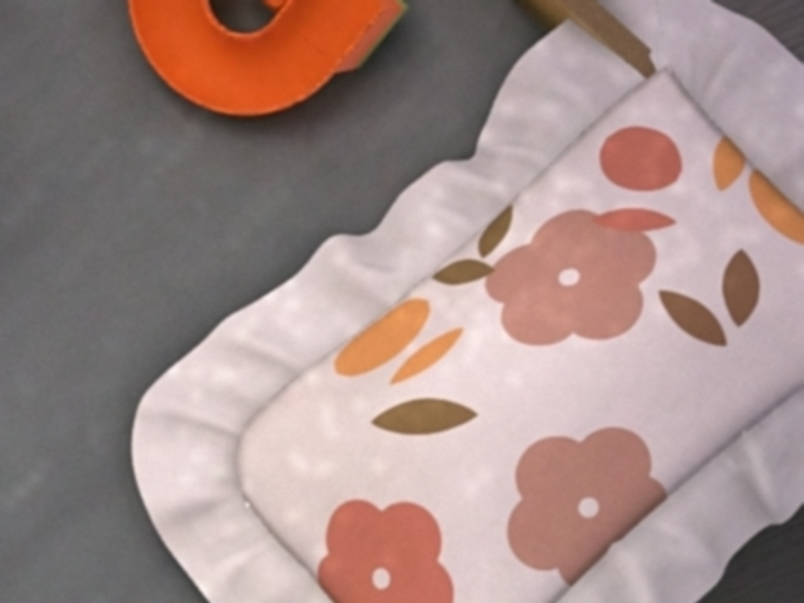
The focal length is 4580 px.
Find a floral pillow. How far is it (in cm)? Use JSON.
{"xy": [483, 549], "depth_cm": 167.9}
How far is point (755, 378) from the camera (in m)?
1.685
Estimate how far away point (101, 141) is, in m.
1.779
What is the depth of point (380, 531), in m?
1.687
